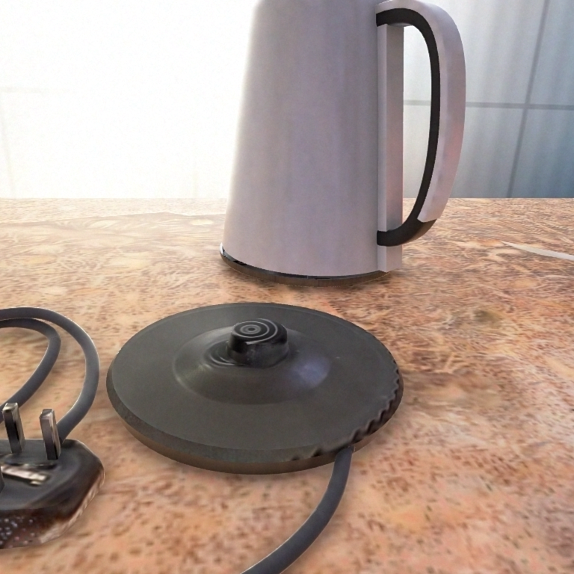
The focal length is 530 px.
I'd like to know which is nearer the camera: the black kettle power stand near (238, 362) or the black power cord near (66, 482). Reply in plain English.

In the depth comparison of the black kettle power stand near (238, 362) and the black power cord near (66, 482), the closer one is the black power cord.

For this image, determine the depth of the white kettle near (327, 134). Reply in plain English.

The estimated depth of the white kettle near (327, 134) from the camera is 380 mm.

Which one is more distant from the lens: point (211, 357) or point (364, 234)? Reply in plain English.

Between point (364, 234) and point (211, 357), the one that lies farther from the camera is point (364, 234).

